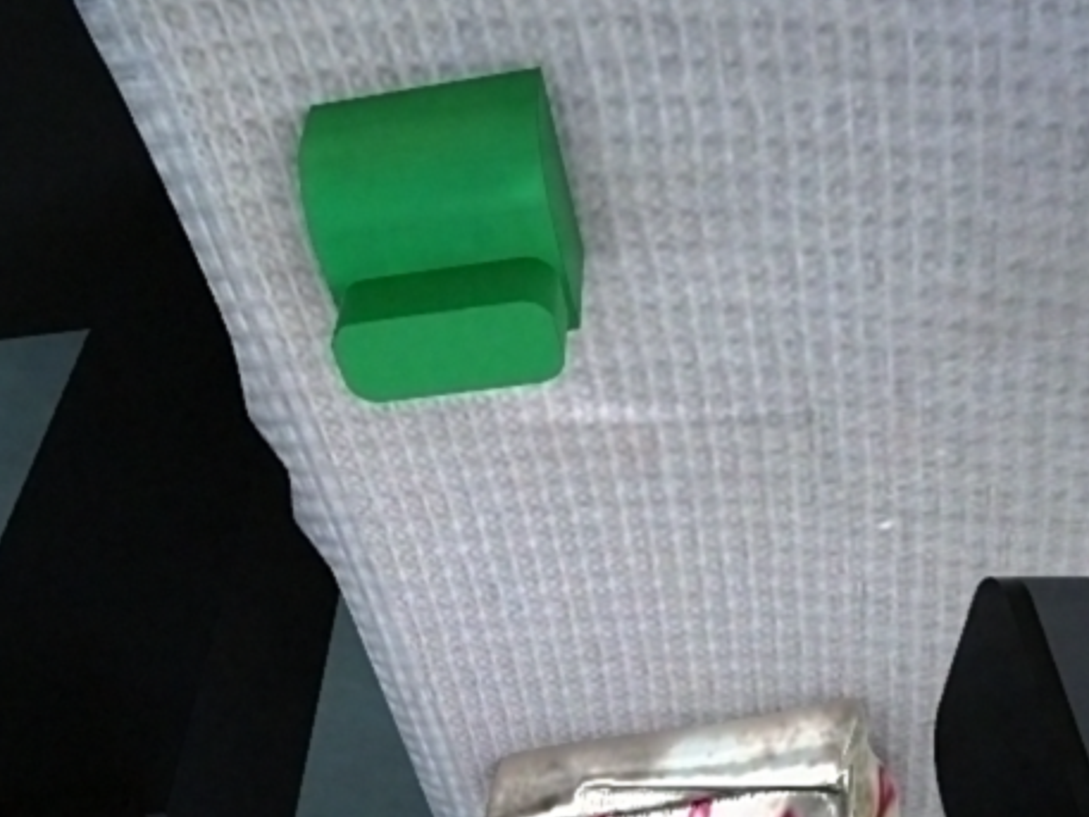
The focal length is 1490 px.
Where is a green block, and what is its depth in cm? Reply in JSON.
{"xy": [432, 277], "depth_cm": 38.0}
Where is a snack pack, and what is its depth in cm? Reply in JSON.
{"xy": [758, 794], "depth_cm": 55.8}
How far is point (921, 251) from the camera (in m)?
0.410
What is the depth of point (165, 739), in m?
0.675
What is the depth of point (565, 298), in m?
0.386
